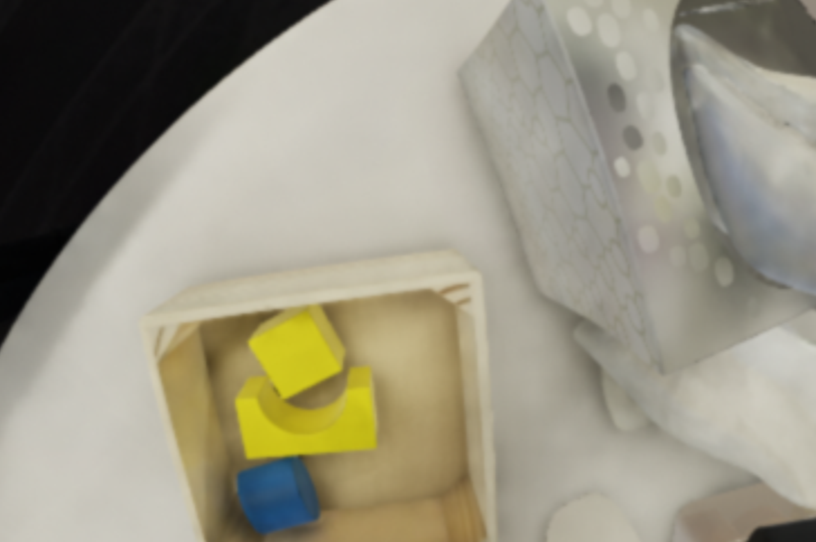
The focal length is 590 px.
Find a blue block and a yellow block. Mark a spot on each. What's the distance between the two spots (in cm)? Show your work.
Blue block: pixel (281, 505), depth ≈ 27.1 cm
Yellow block: pixel (285, 437), depth ≈ 25.8 cm
Gap in the image plane ≈ 3.5 cm
Depth gap = 27.1 − 25.8 = 1.3 cm
Total distance = √(gap in the image plane² + depth gap²) = √(3.5² + 1.3²) = 3.7 cm
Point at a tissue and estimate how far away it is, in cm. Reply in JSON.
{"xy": [781, 207], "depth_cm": 8.5}
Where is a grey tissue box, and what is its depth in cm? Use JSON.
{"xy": [595, 52], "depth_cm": 12.0}
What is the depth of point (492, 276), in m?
0.269
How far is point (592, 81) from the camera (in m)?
0.122
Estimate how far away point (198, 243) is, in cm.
26.7
